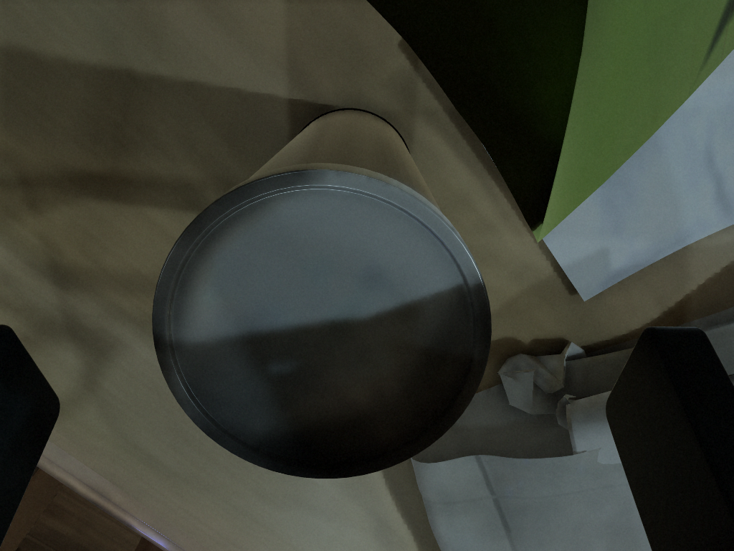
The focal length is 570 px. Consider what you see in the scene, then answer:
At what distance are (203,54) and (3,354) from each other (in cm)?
19.4

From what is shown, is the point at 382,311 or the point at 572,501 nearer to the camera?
the point at 382,311

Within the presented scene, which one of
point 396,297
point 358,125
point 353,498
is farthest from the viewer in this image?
point 353,498

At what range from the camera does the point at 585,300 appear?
26.9 cm

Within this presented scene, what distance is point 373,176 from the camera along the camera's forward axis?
8.7 centimetres

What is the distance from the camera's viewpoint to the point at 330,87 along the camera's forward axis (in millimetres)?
244

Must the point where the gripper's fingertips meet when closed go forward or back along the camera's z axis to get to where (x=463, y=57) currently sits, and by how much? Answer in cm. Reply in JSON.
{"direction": "back", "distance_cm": 7.5}

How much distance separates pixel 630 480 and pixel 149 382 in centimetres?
25.8

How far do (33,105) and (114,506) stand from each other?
214 millimetres

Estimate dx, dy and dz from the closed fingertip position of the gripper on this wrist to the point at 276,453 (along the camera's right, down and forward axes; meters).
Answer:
(-0.011, 0.028, 0.010)

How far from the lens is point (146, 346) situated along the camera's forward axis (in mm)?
284

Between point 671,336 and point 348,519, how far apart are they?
281mm

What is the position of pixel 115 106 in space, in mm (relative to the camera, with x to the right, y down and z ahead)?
(-108, -73, 246)

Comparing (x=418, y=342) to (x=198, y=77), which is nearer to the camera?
(x=418, y=342)

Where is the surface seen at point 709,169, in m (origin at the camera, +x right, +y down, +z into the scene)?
(0.151, -0.047, 0.252)

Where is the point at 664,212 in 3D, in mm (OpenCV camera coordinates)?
(134, -28, 258)

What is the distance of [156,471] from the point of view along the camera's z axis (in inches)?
12.15

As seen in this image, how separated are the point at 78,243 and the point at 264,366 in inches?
8.16

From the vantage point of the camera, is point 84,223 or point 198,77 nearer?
point 198,77

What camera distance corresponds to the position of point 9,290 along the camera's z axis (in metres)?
0.274

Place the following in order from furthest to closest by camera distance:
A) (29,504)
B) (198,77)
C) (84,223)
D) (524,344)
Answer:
(29,504), (524,344), (84,223), (198,77)

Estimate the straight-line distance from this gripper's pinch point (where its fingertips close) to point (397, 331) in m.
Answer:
0.012

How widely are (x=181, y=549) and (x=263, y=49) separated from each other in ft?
0.896

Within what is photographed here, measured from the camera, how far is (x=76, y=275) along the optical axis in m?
0.272

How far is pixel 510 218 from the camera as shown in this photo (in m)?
0.263

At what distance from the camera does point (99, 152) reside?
0.828 feet

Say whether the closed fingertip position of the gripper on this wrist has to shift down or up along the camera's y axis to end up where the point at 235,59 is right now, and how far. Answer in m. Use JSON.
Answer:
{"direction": "up", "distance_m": 0.095}
